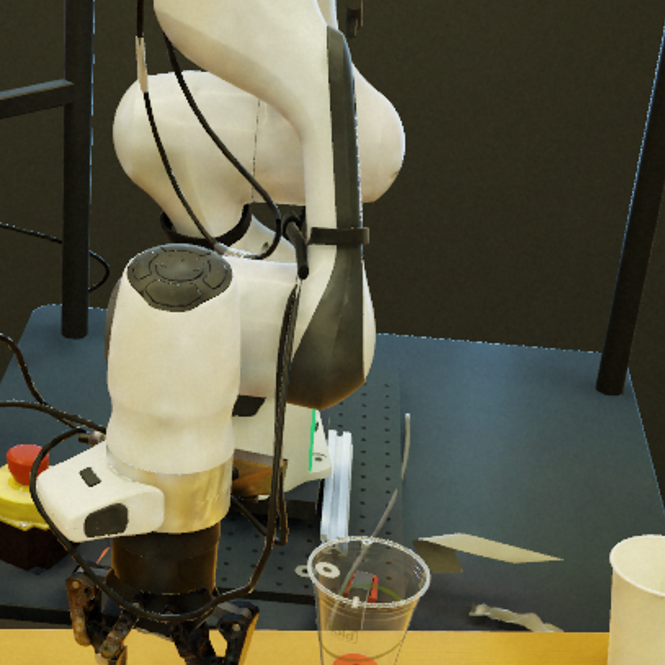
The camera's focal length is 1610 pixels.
Query: How far back from the lens is the transparent cup near (360, 575)? Measure in meters.
Result: Around 1.3 m.
Query: For this photo, is the spot at (178, 321) or the white cup near (657, 603) closer to the camera?
Result: The spot at (178, 321).
Query: Which is farther out, the spot at (77, 187) or the spot at (142, 466)?
Result: The spot at (77, 187) is the more distant one.
Query: Estimate how far from the lens the spot at (51, 355) is. Measure in meters.
Result: It's about 1.9 m away.
Query: From the camera, how far is the spot at (448, 646)? Measure in meters.
Result: The camera is 1.3 m from the spot at (448, 646).
Query: What's the z-distance of the spot at (407, 487) from the camera? Measure in meters.
Result: Roughly 1.7 m.
Query: Give me the depth of the spot at (585, 513). Measure in meters.
Result: Roughly 1.6 m from the viewpoint.
